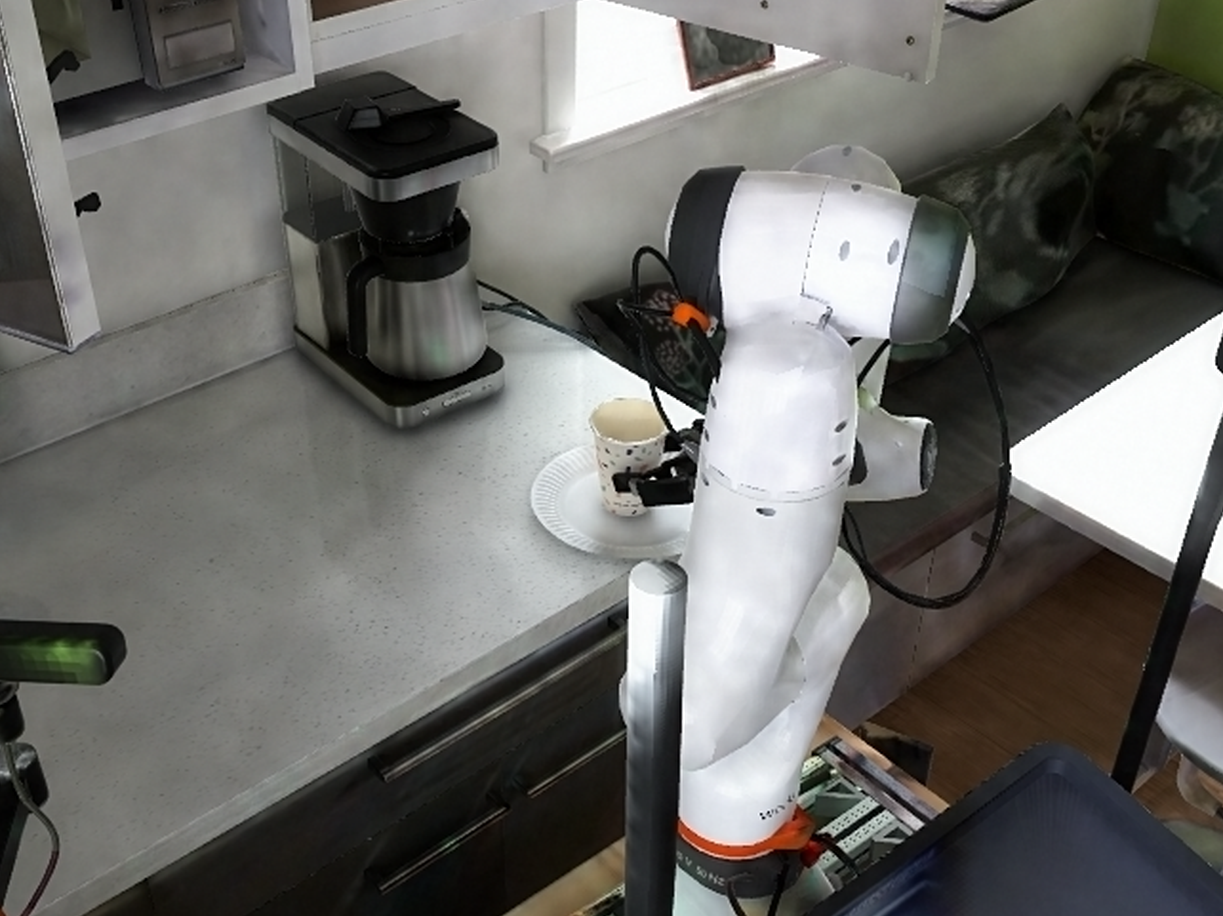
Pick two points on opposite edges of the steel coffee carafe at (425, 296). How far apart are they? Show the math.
Physical size ≈ 16.5 cm
Endpoints: (346, 309), (478, 288)
Apparent size = √((478 − 346)² + (309 − 288)²) = 134 px
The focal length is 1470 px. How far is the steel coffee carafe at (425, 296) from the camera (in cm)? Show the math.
Depth = focal length × physical size ÷ apparent size = 1470 × 16.5 ÷ 134 = 181.0 cm
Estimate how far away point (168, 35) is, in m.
1.26
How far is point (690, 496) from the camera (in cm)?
153.9
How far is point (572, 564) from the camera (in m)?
1.59
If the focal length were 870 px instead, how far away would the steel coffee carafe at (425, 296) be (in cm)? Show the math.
Depth = focal length × physical size ÷ apparent size = 870 × 16.5 ÷ 134 = 107.1 cm
